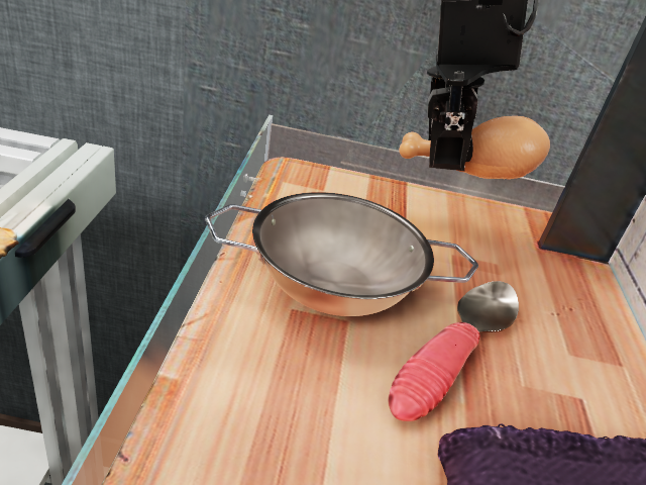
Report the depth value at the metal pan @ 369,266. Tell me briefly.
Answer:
The metal pan @ 369,266 is at a depth of 34 cm.
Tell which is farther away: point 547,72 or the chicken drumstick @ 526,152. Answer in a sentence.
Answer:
Out of point 547,72 and the chicken drumstick @ 526,152, the one further from the camera is point 547,72.
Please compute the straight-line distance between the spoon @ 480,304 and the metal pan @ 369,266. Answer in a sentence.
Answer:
Measured point to point, the spoon @ 480,304 and the metal pan @ 369,266 are 7 cm apart.
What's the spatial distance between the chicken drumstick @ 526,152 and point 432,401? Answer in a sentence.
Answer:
Taking depth into account, the chicken drumstick @ 526,152 and point 432,401 are 18 cm apart.
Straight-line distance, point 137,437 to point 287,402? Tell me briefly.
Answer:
The Euclidean distance from point 137,437 to point 287,402 measures 6 cm.
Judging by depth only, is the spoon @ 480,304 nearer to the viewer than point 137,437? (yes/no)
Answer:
No.
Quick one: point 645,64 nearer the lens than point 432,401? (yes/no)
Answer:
No.
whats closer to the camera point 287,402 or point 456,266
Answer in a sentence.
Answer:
Between point 456,266 and point 287,402, the nearer to the camera turns out to be point 287,402.
